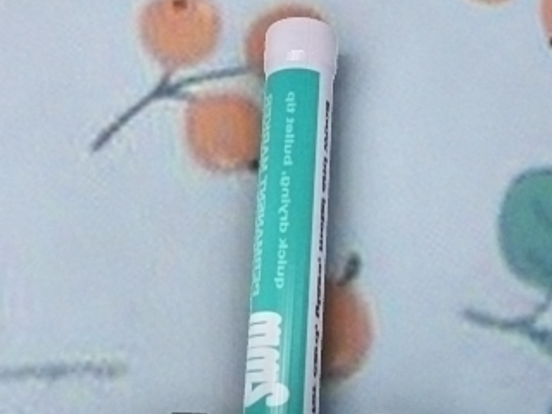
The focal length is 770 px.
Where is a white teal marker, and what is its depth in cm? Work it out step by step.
Position in the image: (285, 247)
Endpoints: (255, 238), (325, 242)
Apparent size = √((325 − 255)² + (242 − 238)²) = 70 px
Physical size ≈ 1.6 cm
Distance = focal length × physical size ÷ apparent size = 770 × 1.6 ÷ 70 = 17.6 cm
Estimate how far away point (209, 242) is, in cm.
18.3
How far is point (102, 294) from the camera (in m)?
0.179
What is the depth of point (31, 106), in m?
0.190
